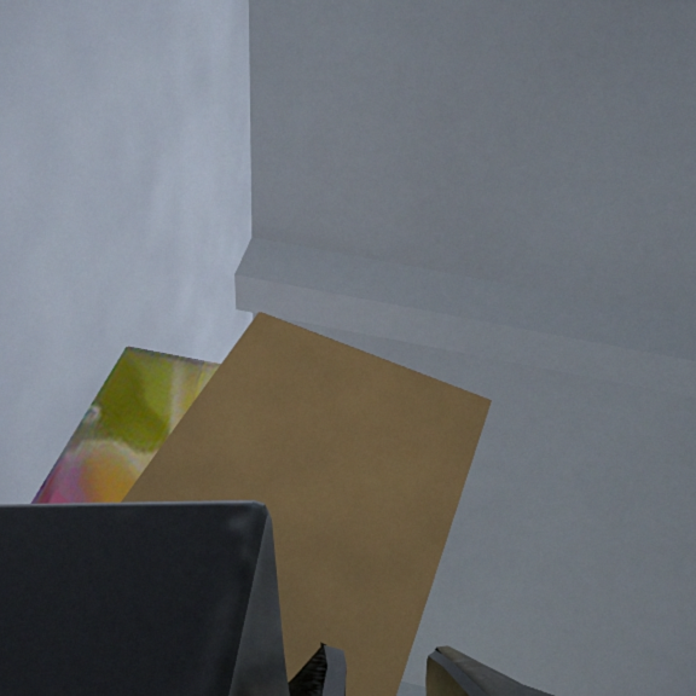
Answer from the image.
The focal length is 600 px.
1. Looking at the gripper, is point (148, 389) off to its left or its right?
Confirmed: left.
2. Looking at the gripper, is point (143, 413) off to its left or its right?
Confirmed: left.
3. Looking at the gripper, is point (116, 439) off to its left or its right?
Confirmed: left.
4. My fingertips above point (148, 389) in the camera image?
No.
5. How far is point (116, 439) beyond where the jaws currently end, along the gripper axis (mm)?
Point (116, 439): 84 mm.
